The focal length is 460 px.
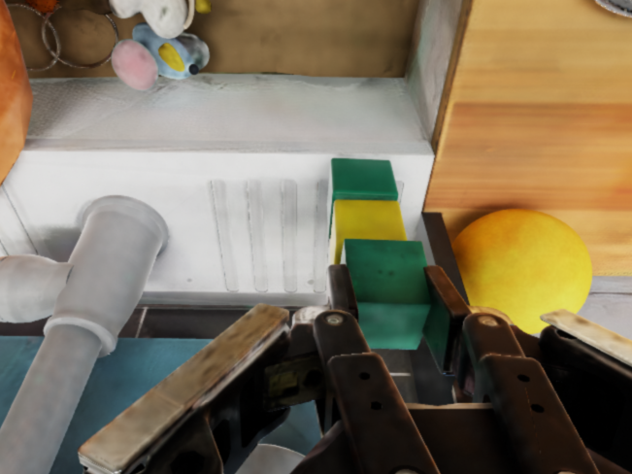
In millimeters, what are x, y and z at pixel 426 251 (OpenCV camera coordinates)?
(57, 7, 239)

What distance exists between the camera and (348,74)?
11.87 inches

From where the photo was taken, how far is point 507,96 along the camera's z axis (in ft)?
0.682

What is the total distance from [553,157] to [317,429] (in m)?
0.170

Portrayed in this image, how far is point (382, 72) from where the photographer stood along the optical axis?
11.85 inches

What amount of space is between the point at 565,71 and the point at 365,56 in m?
0.126

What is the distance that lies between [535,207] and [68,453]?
0.253m

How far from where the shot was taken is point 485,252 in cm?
22.1

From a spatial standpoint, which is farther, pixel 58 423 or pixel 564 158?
pixel 564 158

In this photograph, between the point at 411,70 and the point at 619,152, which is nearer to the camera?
the point at 619,152

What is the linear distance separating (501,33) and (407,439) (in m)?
0.170

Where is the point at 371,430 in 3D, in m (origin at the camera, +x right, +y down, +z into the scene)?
(0.010, 0.034, 0.080)

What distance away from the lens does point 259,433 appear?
116mm

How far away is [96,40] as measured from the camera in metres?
0.282

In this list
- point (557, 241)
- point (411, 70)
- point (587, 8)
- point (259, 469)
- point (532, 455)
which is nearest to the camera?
point (532, 455)

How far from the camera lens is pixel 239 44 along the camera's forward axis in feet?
0.962

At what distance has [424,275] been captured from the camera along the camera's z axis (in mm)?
162
